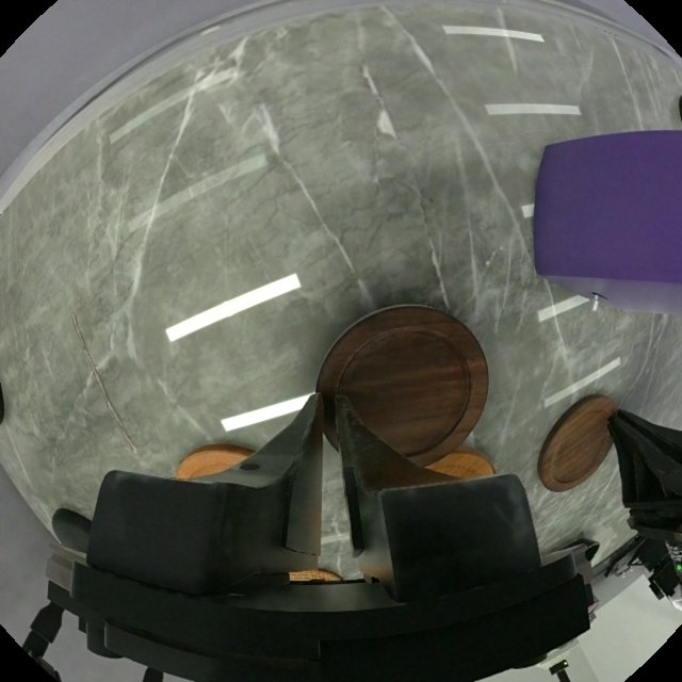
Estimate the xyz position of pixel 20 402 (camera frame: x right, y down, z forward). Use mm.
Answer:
(-288, 55, 161)

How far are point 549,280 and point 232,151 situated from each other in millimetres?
193

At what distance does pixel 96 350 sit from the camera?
15.4 centimetres

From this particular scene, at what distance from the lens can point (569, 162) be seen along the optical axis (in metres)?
0.110

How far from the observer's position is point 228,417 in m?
0.169

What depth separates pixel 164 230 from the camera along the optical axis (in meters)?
0.139

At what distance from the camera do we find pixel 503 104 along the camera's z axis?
0.411ft

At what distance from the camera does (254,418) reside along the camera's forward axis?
169 mm

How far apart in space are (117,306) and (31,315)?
0.099 meters

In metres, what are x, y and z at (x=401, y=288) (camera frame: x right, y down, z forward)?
(0.031, -0.027, 0.153)

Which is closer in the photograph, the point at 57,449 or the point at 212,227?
the point at 212,227

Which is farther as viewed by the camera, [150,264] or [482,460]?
[482,460]

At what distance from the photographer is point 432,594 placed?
2.1 centimetres

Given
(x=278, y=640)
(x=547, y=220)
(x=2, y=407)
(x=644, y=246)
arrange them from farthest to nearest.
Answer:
(x=2, y=407) > (x=547, y=220) > (x=644, y=246) > (x=278, y=640)

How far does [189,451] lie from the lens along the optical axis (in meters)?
0.175

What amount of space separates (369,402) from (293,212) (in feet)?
0.332

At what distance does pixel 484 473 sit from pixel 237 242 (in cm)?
20.9

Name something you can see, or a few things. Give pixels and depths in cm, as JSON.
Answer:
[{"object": "dark brown coaster", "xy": [577, 432], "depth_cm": 18.0}]
